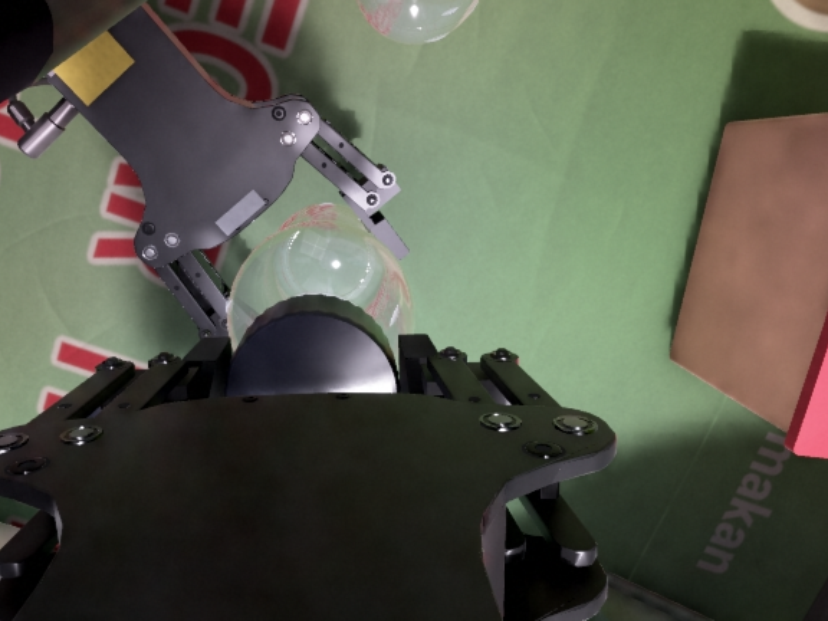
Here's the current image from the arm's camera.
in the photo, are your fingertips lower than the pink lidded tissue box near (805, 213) yes
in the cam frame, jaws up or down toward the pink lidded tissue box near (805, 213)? up
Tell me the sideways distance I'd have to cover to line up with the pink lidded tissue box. right: 20.8 cm
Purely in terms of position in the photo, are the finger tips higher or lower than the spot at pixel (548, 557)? higher
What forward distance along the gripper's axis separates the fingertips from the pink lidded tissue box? 13.4 cm
